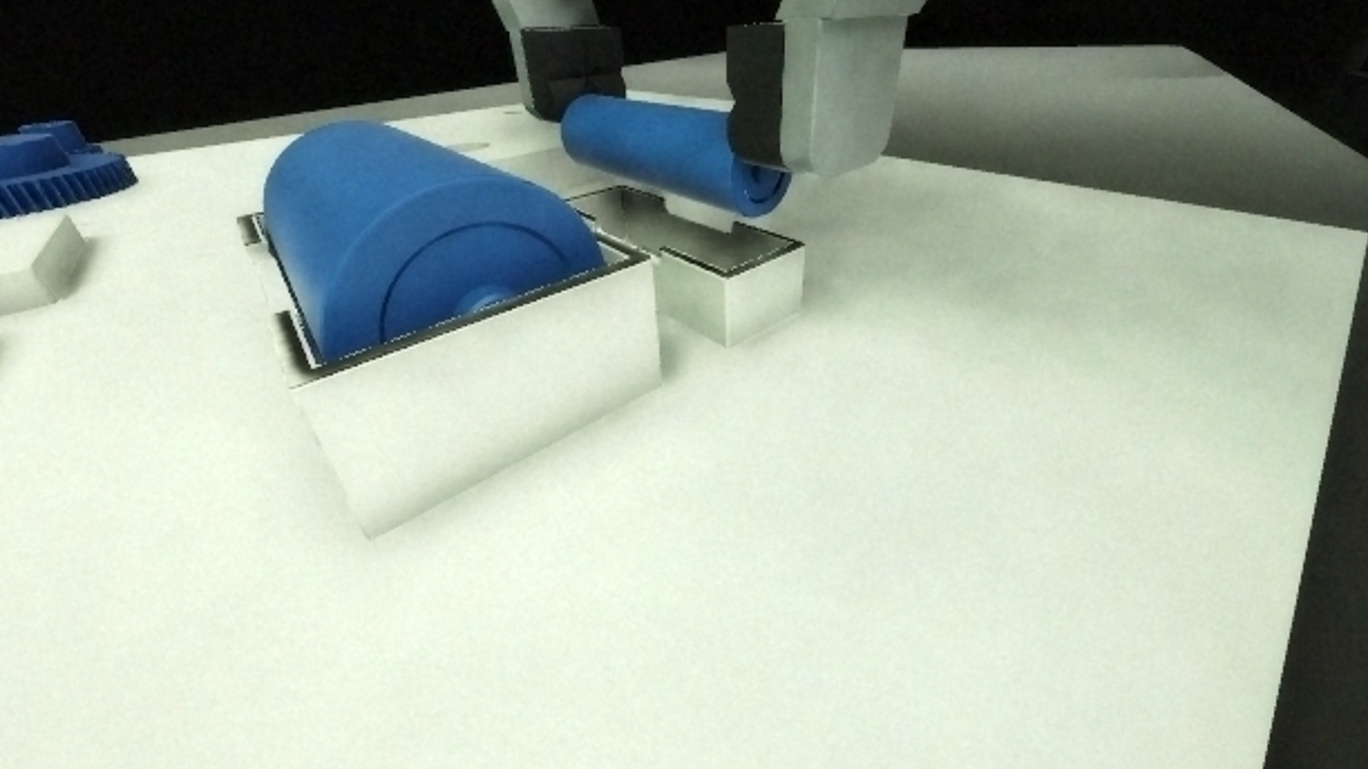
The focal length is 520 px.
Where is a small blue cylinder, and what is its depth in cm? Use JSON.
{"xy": [611, 126], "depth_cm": 9.5}
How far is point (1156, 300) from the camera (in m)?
0.091
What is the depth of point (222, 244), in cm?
13.7
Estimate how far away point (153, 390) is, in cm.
8.1
